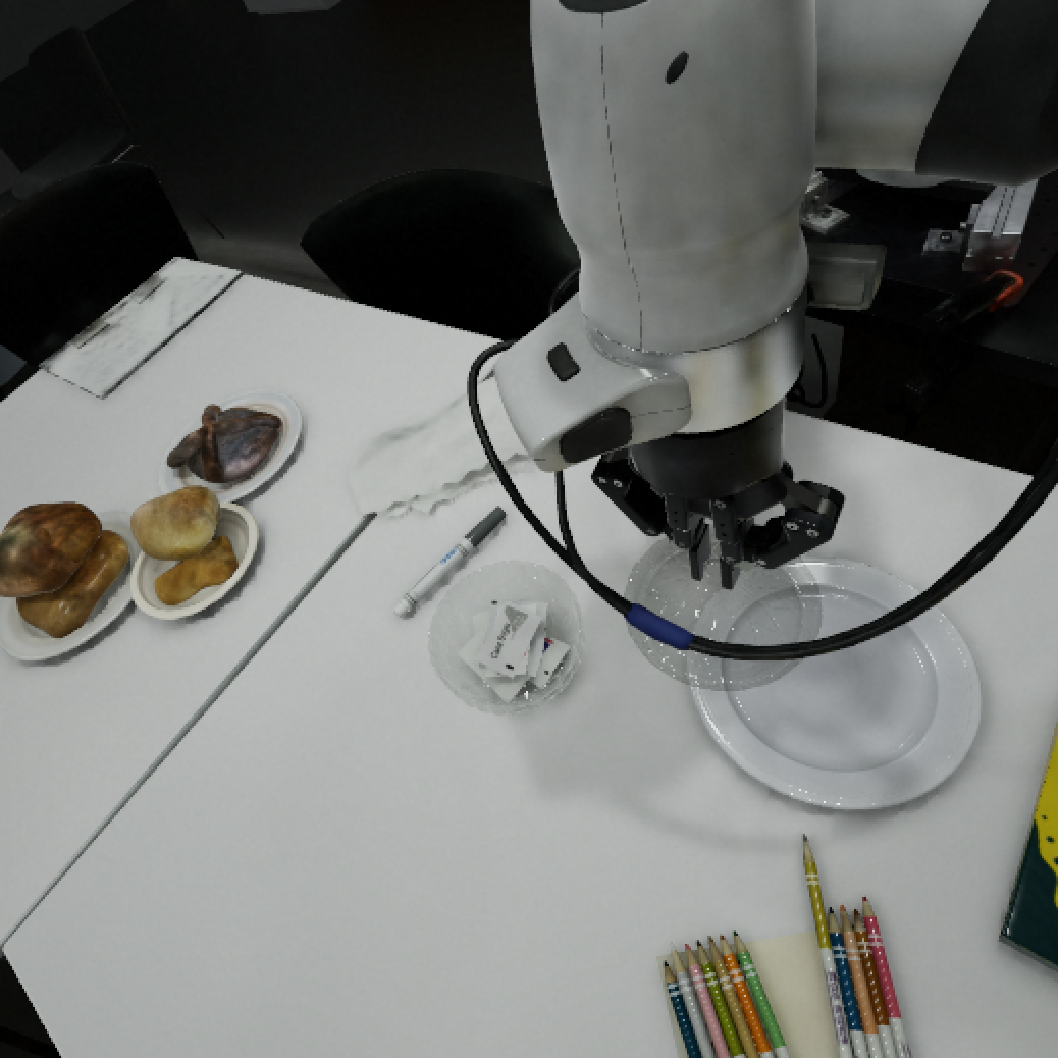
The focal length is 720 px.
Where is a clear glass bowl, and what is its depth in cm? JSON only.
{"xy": [561, 610], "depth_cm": 59.7}
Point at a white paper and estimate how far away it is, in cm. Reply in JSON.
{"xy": [398, 478], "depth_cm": 76.8}
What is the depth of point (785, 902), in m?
0.448
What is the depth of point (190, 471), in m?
0.881
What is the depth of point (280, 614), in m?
0.705
